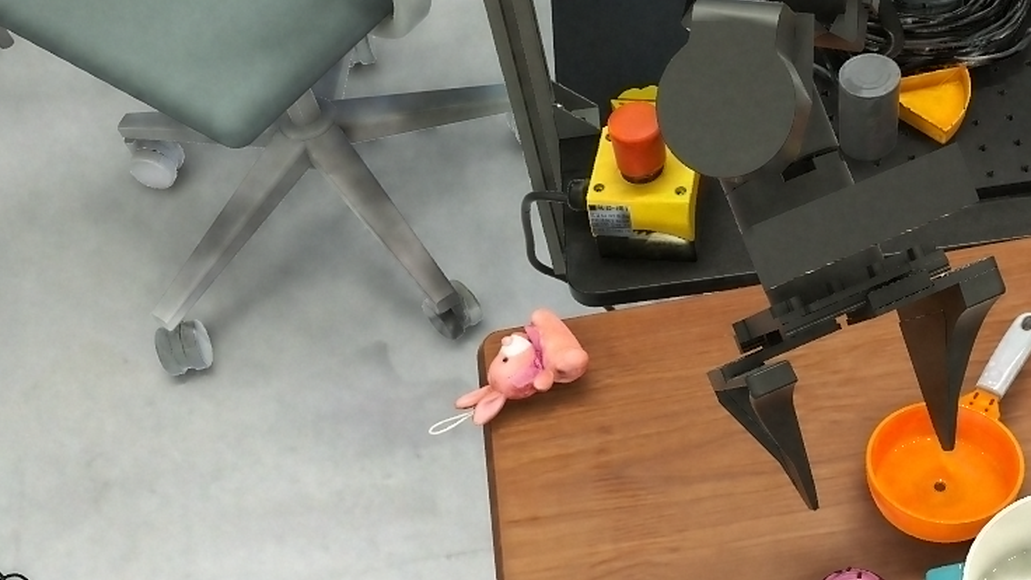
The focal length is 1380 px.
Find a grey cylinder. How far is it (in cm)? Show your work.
Position in the image: (860, 133)
Edge pixels: (869, 53), (869, 160)
Size in the image = 160 − 53 = 107 px
Actual size ≈ 7.4 cm
Distance = focal length × actual size / size in the image = 1380 × 7.4 / 107 = 95.4 cm
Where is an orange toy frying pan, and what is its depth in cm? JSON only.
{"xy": [909, 478], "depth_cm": 81.4}
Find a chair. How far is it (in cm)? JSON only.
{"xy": [143, 17], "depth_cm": 150.0}
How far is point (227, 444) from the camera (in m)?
1.798
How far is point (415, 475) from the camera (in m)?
1.748
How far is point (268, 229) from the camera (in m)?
1.977
